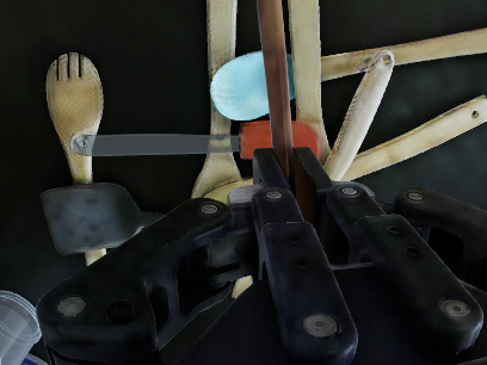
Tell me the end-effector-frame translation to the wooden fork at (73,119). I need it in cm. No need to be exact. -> left 15 centimetres; down 7 centimetres; forward 28 centimetres
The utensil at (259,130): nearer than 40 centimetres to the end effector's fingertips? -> yep
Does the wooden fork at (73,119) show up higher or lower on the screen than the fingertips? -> higher
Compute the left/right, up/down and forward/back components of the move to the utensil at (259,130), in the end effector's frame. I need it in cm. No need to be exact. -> right 3 centimetres; down 6 centimetres; forward 23 centimetres
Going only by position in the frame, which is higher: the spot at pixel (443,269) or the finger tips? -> the finger tips
